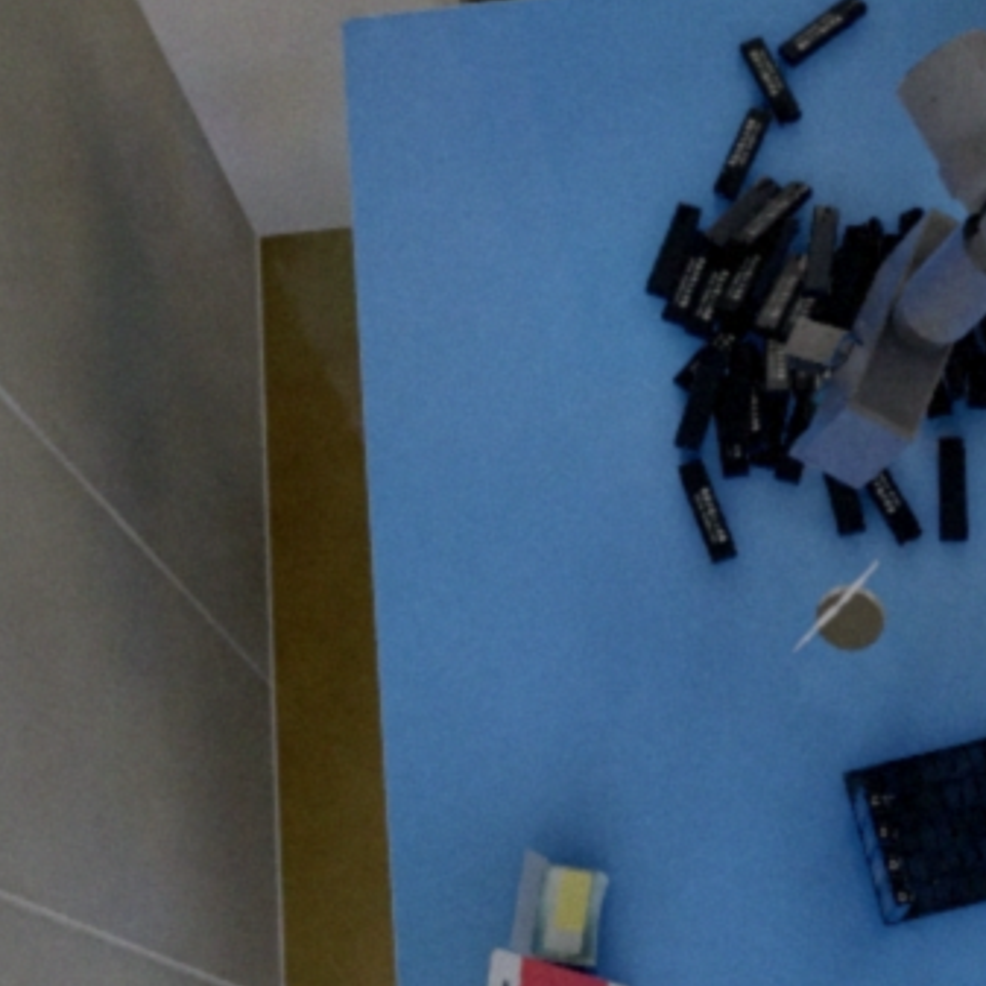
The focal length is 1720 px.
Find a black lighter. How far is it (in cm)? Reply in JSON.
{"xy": [709, 504], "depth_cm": 123.0}
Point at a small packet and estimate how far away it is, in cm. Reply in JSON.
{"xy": [548, 934], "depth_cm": 112.9}
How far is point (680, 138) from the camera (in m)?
1.333
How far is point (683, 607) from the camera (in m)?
1.221
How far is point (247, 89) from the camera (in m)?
2.052
